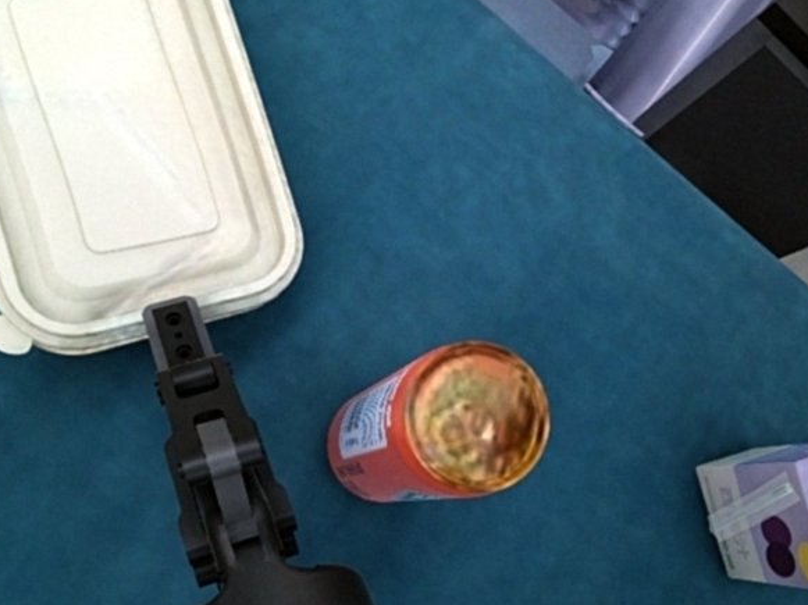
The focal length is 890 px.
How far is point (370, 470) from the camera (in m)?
0.375
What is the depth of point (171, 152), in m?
0.384
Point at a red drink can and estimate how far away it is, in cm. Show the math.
Pixel: (408, 434)
Endpoints: (434, 350), (442, 499)
Span in pixels = sqrt((442 - 434)^2 + (499 - 350)^2) = 149 px
Physical span ≈ 5.6 cm
Distance from the camera = focal length * physical span / span in pixels = 890 * 5.6 / 149 = 33.4 cm
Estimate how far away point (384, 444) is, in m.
0.337
